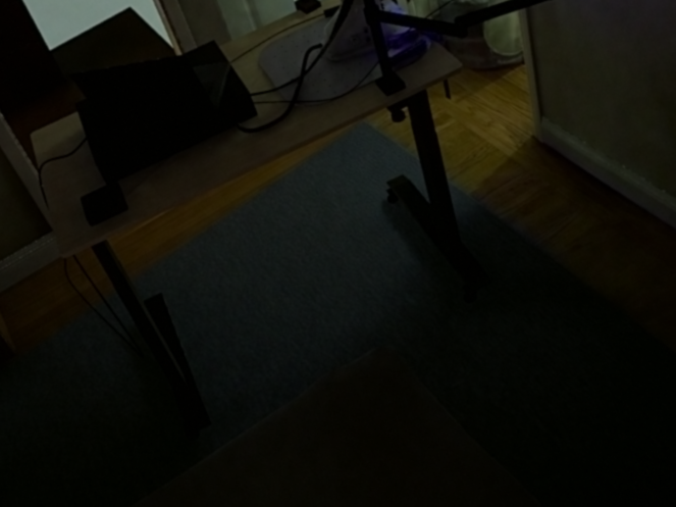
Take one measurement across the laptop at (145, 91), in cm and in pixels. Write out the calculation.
Physical size ~ 40.3 cm
Edges: (87, 100), (226, 79)
Size in the image = sqrt((226 - 87)**2 + (100 - 79)**2) = 141 px
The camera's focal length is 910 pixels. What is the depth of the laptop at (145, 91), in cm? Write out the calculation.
Distance from the camera = focal length * physical size / size in the image = 910 * 40.3 / 141 = 260.1 cm
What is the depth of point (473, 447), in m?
2.150
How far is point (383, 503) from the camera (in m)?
2.110
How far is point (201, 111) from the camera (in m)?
2.568
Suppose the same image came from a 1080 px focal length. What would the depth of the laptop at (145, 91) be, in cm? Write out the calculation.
Distance from the camera = focal length * physical size / size in the image = 1080 * 40.3 / 141 = 308.7 cm
